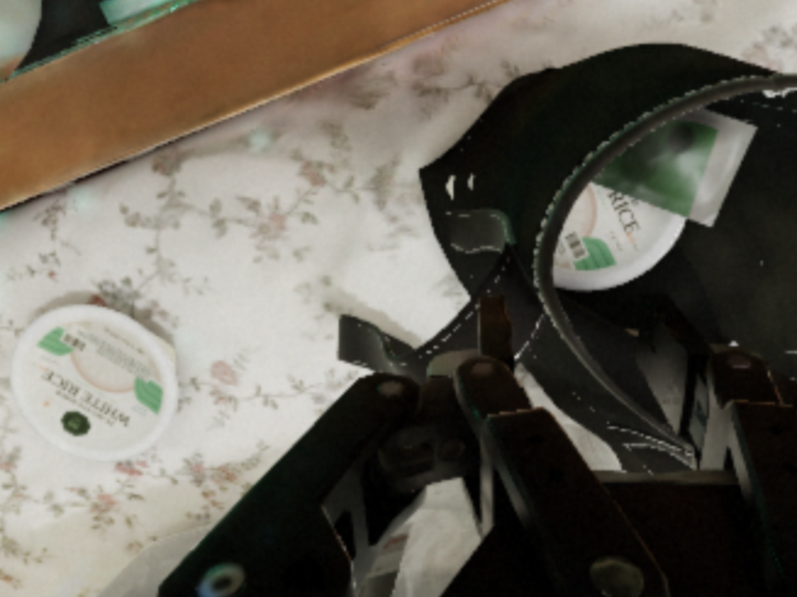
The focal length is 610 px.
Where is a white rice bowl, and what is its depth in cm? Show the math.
Location: (88, 378)
Opposite edges: (9, 383), (177, 383)
Span in the image = 177 - 9 = 168 px
True span: about 13.8 cm
Depth = focal length * true span / span in the image = 610 * 13.8 / 168 = 50.1 cm
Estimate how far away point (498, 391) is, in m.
0.115
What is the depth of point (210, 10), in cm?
35.6
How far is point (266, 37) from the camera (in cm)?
36.0
